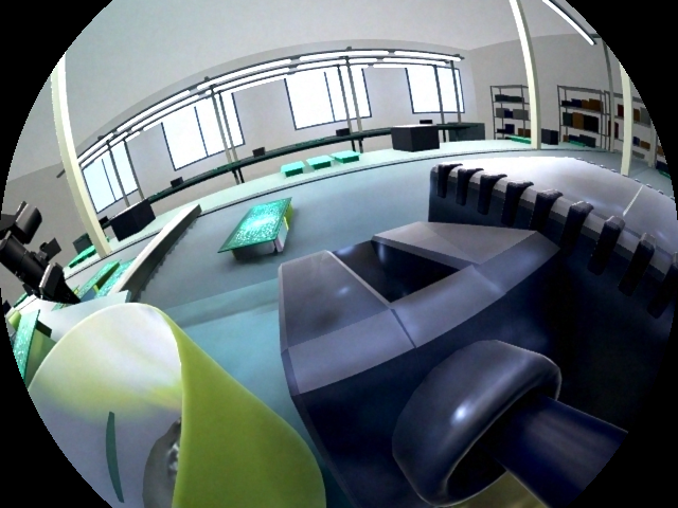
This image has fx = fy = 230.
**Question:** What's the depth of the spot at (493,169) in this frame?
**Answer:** 77mm

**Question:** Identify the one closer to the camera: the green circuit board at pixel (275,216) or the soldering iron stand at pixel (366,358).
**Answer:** The soldering iron stand

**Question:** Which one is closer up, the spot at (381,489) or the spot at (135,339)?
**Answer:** The spot at (381,489)

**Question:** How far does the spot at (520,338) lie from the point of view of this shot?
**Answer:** 42mm

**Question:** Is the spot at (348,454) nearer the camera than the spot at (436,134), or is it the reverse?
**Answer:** The spot at (348,454)

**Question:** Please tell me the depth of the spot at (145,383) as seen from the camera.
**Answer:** 69mm

